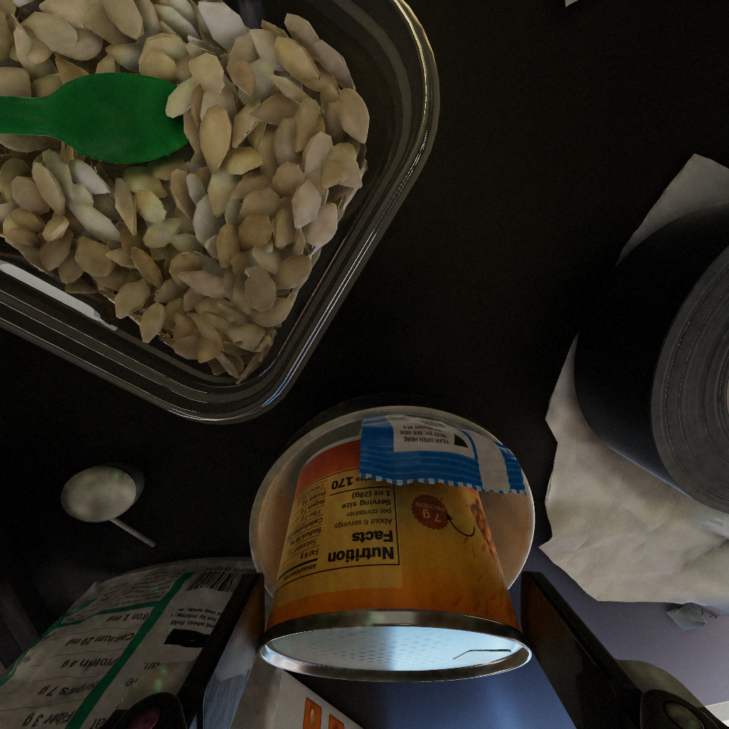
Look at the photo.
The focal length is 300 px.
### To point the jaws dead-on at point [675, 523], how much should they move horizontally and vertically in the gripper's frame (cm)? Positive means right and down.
20.7, 3.4

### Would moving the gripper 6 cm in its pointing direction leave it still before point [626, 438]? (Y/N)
N.

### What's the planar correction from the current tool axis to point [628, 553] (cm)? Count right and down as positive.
18.1, 5.9

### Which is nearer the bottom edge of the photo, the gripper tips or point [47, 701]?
Point [47, 701].

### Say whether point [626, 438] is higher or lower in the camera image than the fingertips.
Higher.

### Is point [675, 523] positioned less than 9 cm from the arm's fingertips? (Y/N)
N.

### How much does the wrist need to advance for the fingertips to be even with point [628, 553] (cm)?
9.8

